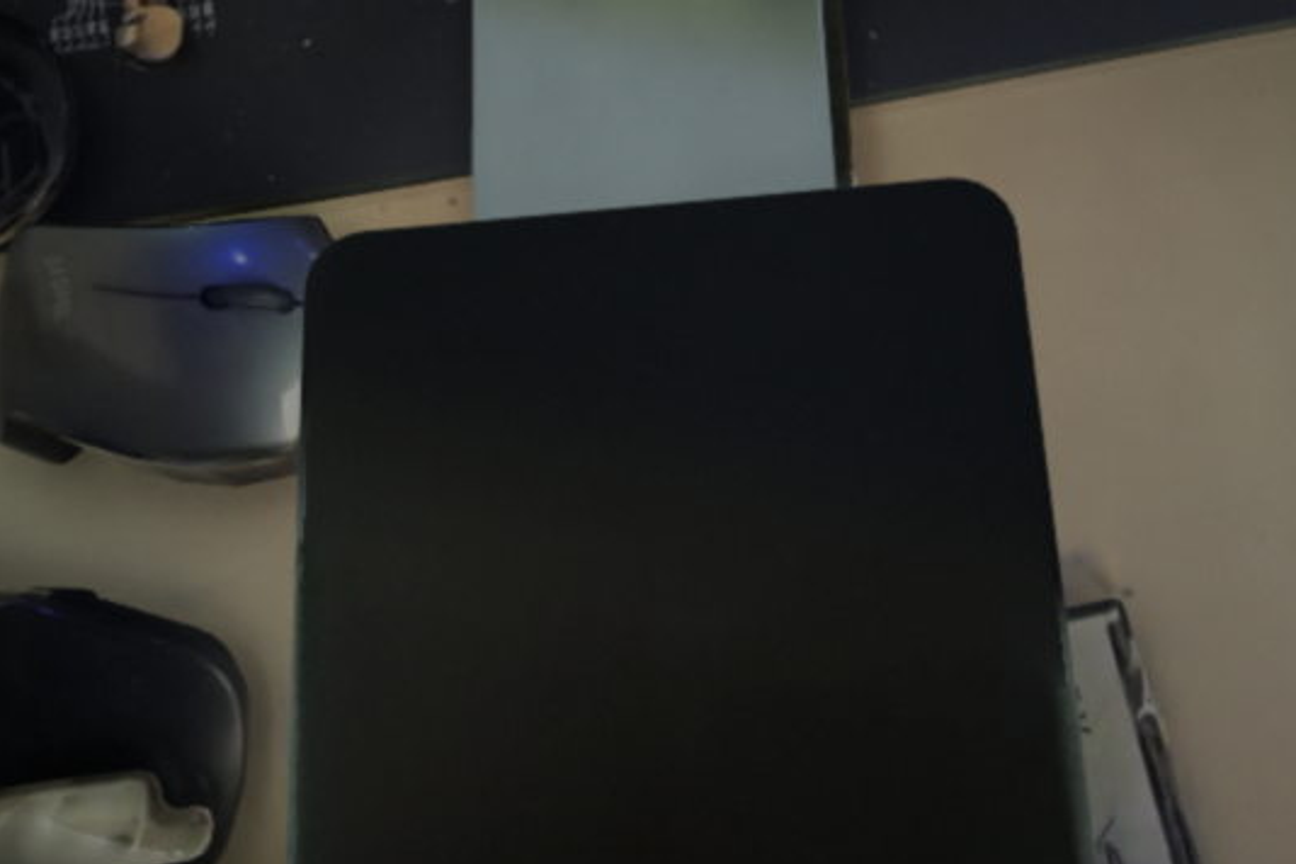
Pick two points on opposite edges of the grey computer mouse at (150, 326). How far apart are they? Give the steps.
Real size ≈ 4.8 cm
Edge pixels: (130, 468), (165, 226)
Size in pixels = sqrt((165 - 130)^2 + (468 - 226)^2) = 245 px
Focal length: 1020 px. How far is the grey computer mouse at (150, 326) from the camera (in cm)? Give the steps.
Depth = focal length * real size / size in pixels = 1020 * 4.8 / 245 = 20.0 cm
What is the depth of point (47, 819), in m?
0.16
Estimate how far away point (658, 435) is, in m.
0.11
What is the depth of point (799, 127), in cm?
20.7
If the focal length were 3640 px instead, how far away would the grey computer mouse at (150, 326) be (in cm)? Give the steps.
Depth = focal length * real size / size in pixels = 3640 * 4.8 / 245 = 71.3 cm
